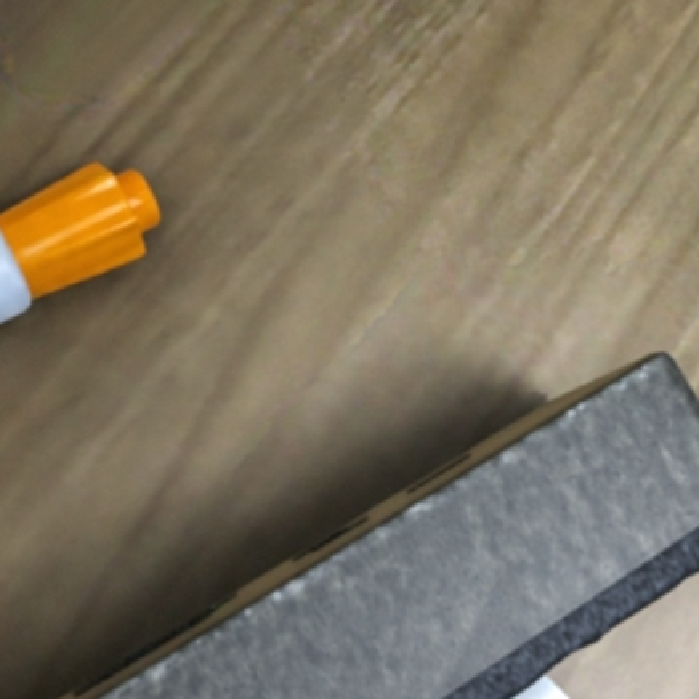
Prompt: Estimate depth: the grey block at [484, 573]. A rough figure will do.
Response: 18 centimetres.

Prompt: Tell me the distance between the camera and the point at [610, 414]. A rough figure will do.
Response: 19 centimetres.

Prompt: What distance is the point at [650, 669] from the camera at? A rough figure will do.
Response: 24 centimetres.

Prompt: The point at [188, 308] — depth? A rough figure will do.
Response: 24 centimetres.

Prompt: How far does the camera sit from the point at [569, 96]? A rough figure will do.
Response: 26 centimetres.

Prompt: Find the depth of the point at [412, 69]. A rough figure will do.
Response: 25 centimetres.

